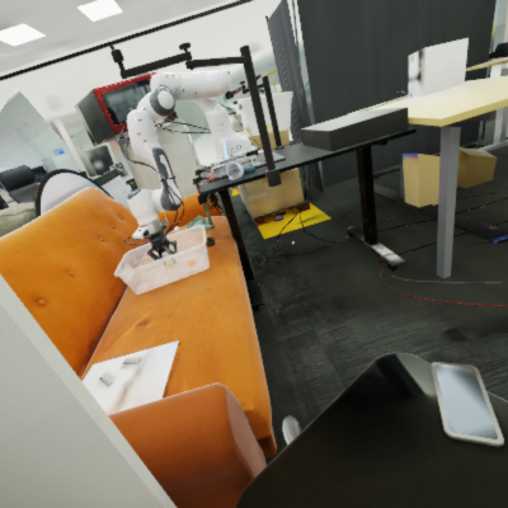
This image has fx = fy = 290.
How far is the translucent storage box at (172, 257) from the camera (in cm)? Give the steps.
Real span: about 36.8 cm
Endpoints: (120, 277), (205, 245)
Span in pixels = sqrt((205 - 120)^2 + (277 - 245)^2) = 91 px
Depth = focal length * real span / span in pixels = 290 * 36.8 / 91 = 117.3 cm
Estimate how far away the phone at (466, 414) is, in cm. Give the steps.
Real span: about 14.4 cm
Endpoints: (448, 363), (477, 443)
Span in pixels = sqrt((477 - 448)^2 + (443 - 363)^2) = 85 px
Depth = focal length * real span / span in pixels = 290 * 14.4 / 85 = 49.1 cm
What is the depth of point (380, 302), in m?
1.421
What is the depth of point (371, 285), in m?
1.559
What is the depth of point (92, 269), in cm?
122.1
